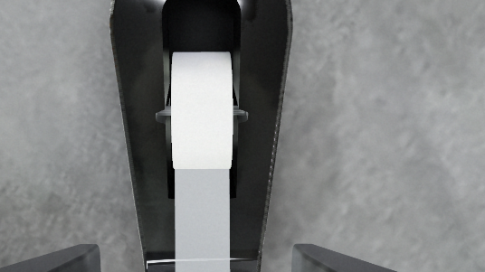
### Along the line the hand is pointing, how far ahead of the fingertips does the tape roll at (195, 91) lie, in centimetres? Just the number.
7.8

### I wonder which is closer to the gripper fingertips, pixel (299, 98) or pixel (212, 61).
pixel (212, 61)

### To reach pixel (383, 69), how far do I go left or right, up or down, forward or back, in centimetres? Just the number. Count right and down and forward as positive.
7.5, -0.9, 14.3

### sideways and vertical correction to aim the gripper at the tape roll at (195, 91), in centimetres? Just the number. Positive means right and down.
-0.2, -1.6

